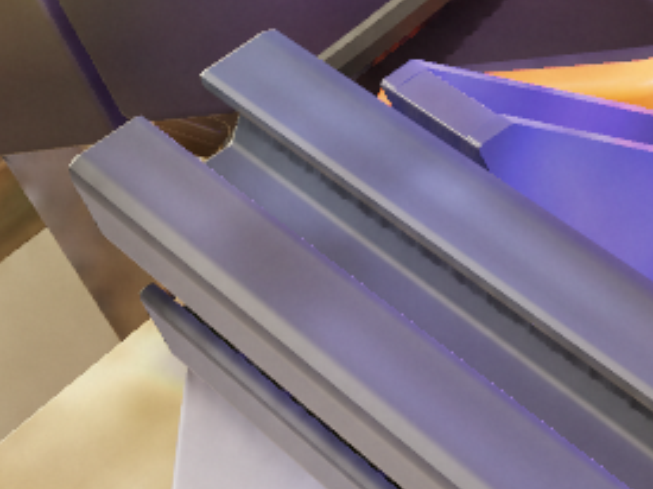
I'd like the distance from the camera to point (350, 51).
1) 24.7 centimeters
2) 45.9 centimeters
2
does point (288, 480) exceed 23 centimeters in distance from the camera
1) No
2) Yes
2
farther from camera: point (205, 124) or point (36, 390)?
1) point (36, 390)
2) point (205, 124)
1
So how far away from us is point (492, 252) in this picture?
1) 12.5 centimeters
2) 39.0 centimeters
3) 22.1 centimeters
2
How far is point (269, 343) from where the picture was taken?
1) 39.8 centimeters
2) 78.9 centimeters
1
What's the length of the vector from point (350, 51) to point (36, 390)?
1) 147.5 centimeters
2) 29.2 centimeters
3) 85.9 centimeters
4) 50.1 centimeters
3
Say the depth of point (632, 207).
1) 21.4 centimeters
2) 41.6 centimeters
2
